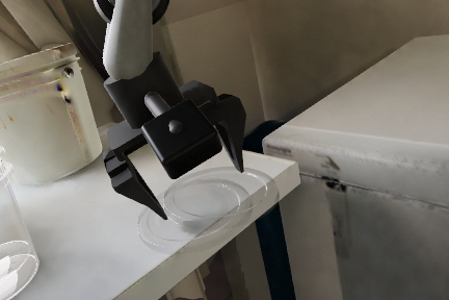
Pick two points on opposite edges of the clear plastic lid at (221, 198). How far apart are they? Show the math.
Real size ≈ 12.2 cm
Endpoints: (163, 198), (279, 198)
Apparent size = 279 - 163 = 116 px
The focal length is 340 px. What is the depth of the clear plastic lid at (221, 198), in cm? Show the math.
Distance from the camera = focal length · real size / apparent size = 340 · 12.2 / 116 = 35.8 cm
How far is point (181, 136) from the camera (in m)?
0.219
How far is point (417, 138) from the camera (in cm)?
37.9
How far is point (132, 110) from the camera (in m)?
0.285
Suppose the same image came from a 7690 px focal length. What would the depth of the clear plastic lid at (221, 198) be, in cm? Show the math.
Distance from the camera = focal length · real size / apparent size = 7690 · 12.2 / 116 = 808.8 cm
